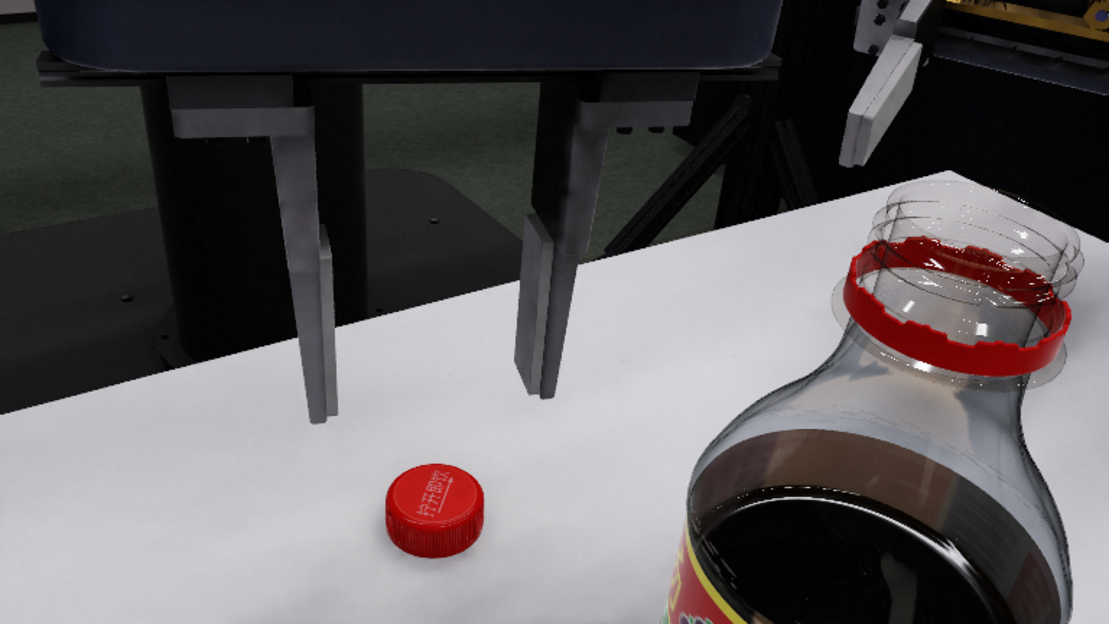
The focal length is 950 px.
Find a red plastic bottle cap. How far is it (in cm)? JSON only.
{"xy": [432, 499], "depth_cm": 28.3}
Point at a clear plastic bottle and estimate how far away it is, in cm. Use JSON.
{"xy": [942, 361], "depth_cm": 12.5}
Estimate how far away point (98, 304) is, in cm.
85.0
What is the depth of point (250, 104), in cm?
19.0
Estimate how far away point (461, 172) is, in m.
2.142
